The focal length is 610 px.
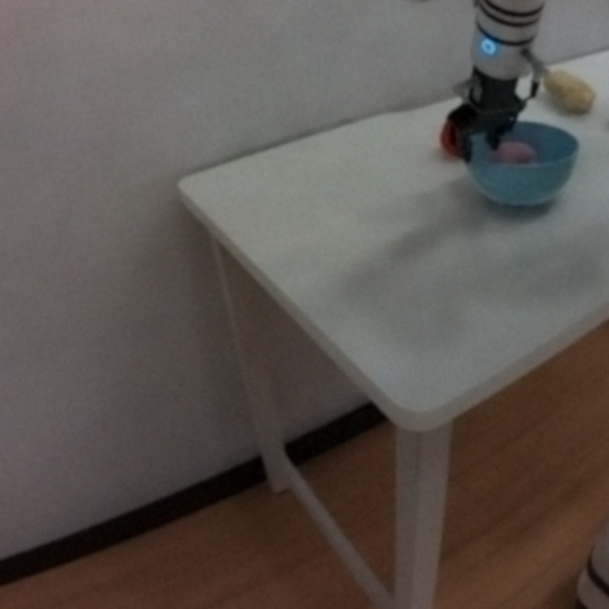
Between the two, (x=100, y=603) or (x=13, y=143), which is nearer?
(x=13, y=143)

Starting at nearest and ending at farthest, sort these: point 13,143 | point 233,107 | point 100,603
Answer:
point 13,143 < point 233,107 < point 100,603

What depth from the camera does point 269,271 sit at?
675 mm

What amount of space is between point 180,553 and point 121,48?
3.226ft

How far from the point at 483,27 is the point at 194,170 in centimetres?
55.9

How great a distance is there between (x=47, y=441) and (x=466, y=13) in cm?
111.0

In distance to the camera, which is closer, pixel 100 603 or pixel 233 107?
pixel 233 107

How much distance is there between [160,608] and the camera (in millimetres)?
1099

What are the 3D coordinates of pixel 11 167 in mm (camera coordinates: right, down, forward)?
(-413, -189, 780)

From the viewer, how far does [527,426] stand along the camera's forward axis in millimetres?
1373

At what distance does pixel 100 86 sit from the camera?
789 millimetres

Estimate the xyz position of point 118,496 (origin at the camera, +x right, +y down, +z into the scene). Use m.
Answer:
(-0.371, 0.399, 1.176)

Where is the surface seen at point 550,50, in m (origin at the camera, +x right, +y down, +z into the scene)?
(0.547, -0.537, 1.183)

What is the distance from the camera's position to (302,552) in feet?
3.893

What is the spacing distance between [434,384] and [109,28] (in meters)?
0.635

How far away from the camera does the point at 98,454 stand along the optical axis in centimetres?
110.0

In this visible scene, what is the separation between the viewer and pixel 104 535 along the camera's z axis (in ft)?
3.932

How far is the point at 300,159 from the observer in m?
0.922

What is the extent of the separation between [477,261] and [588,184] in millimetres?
248

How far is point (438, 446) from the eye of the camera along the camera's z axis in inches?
22.42

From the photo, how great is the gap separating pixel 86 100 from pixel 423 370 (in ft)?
1.959

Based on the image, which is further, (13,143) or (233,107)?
(233,107)

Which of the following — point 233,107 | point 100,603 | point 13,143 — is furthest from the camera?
point 100,603
